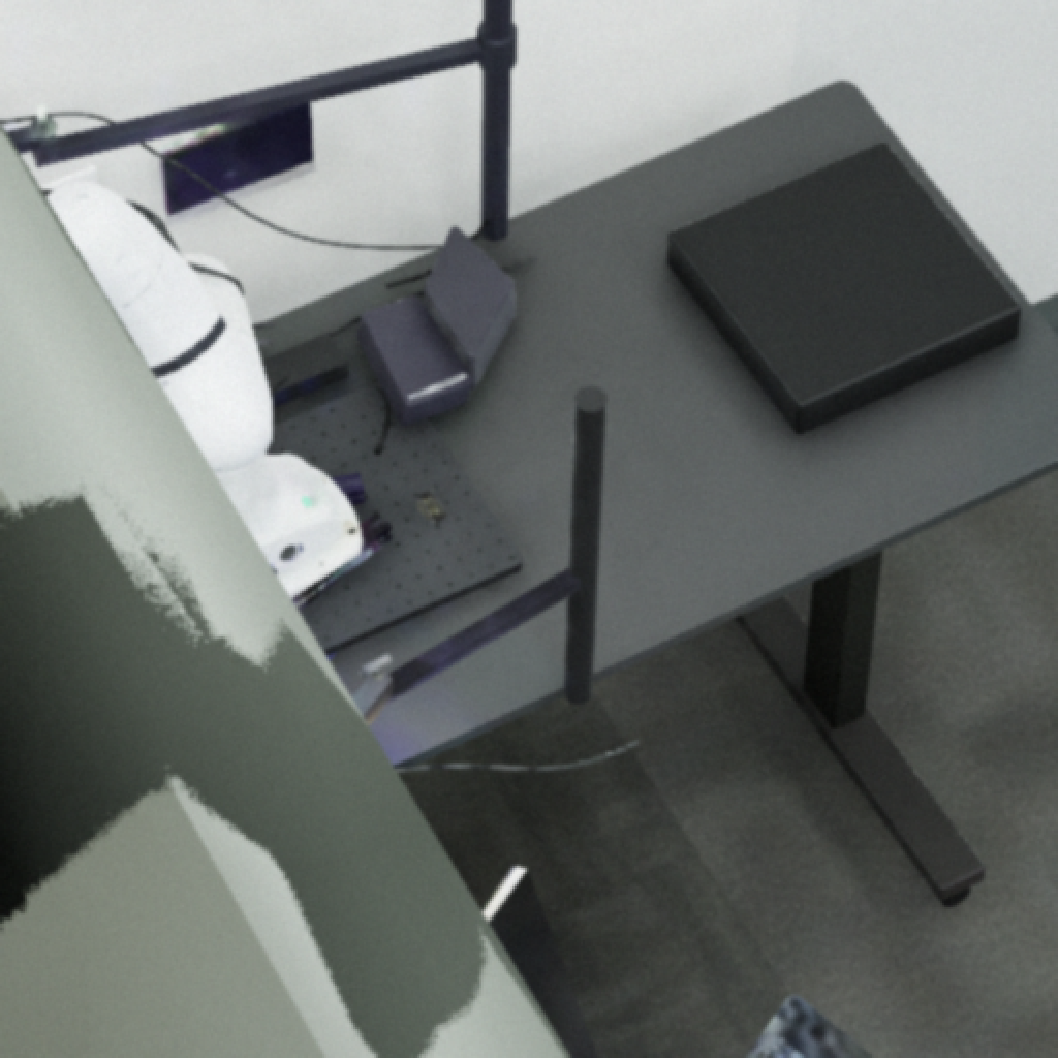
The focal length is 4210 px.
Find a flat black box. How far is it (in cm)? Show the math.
Position in the image: (800, 259)
Opposite edges: (723, 338), (960, 232)
Span in the image = sqrt((960 - 723)^2 + (338 - 232)^2) = 260 px
Physical span ≈ 30.7 cm
Distance = focal length * physical span / span in the image = 4210 * 30.7 / 260 = 497.1 cm
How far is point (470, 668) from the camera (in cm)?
457.4
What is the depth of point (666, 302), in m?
4.890
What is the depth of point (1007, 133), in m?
5.624
